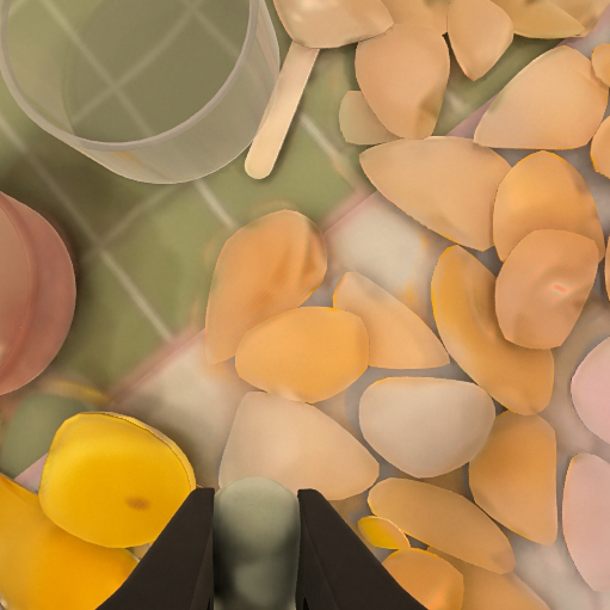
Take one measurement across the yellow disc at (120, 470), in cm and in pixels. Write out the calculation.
Actual size: about 4.0 cm
Edge pixels: (85, 540), (144, 423)
Apparent size = sqrt((144 - 85)^2 + (540 - 423)^2) = 131 px
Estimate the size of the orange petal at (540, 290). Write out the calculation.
Actual size: about 3.7 cm
Edge pixels: (516, 344), (567, 231)
Apparent size = sqrt((567 - 516)^2 + (344 - 231)^2) = 124 px
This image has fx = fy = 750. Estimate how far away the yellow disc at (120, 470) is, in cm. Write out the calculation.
Distance = focal length * actual size / apparent size = 750 * 4.0 / 131 = 22.9 cm
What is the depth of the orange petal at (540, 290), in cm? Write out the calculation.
Distance = focal length * actual size / apparent size = 750 * 3.7 / 124 = 22.4 cm
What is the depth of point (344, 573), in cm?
7.7
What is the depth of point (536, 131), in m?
0.226
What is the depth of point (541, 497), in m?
0.219
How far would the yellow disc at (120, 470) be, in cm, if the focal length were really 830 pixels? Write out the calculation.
Distance = focal length * actual size / apparent size = 830 * 4.0 / 131 = 25.3 cm
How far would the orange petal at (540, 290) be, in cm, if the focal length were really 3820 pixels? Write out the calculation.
Distance = focal length * actual size / apparent size = 3820 * 3.7 / 124 = 114.0 cm
